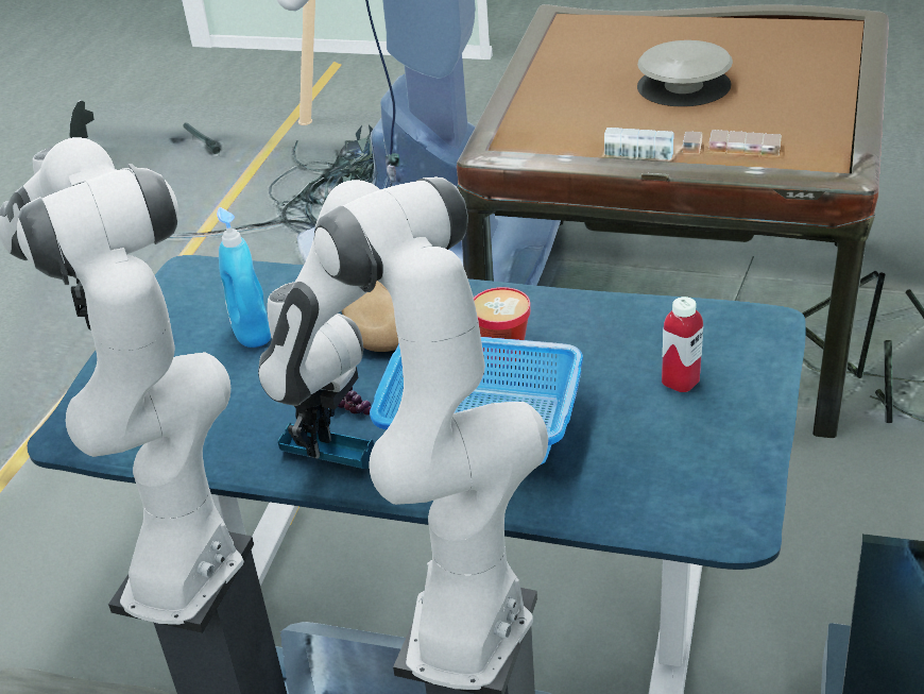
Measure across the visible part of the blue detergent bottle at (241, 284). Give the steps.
Actual size ≈ 21.8 cm
Edge pixels: (234, 246), (254, 347)
Size in pixels = sqrt((254 - 234)^2 + (347 - 246)^2) = 103 px
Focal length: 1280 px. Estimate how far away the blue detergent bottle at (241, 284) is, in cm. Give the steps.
Depth = focal length * actual size / size in pixels = 1280 * 21.8 / 103 = 270.9 cm
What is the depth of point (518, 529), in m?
2.167
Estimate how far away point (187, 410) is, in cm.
194.4
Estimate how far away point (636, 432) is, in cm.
232.0
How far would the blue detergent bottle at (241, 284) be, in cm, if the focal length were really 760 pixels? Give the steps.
Depth = focal length * actual size / size in pixels = 760 * 21.8 / 103 = 160.9 cm
